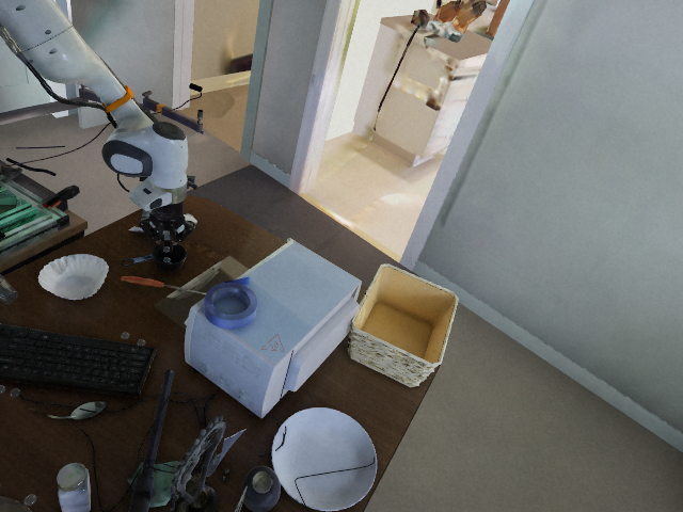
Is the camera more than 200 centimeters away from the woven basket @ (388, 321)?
No.
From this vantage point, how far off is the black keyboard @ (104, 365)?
105.8 centimeters.
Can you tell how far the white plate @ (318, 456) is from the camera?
103.5 centimeters.
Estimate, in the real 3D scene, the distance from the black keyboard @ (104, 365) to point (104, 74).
62.4 centimeters.
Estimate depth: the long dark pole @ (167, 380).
102.7 centimeters.
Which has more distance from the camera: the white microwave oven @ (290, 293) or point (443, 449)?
Point (443, 449).
